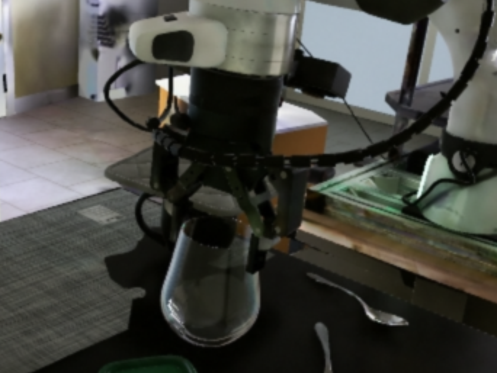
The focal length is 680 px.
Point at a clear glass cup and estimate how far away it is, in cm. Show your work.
Location: (205, 288)
Edge pixels: (210, 216), (210, 346)
Size in pixels = 346 - 216 = 130 px
True size ≈ 11.9 cm
Distance from the camera = focal length × true size / size in pixels = 680 × 11.9 / 130 = 62.2 cm
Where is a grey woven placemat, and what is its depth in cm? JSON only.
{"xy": [9, 279], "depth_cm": 83.3}
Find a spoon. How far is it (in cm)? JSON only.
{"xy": [385, 320], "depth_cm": 83.0}
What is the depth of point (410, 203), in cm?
111.7
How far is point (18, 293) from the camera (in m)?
0.804
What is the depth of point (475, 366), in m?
0.759
